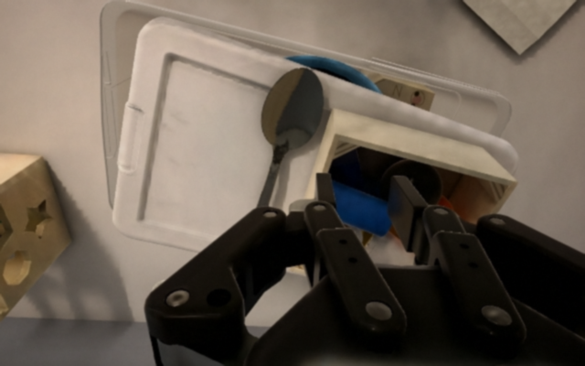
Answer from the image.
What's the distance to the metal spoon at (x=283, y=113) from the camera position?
approx. 27.4 centimeters
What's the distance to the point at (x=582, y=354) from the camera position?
approx. 7.1 centimeters
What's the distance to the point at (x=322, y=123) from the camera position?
approx. 28.1 centimeters
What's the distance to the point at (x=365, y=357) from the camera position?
approx. 6.9 centimeters
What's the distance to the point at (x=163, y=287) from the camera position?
approx. 8.3 centimeters
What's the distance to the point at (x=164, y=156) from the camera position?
approx. 29.3 centimeters
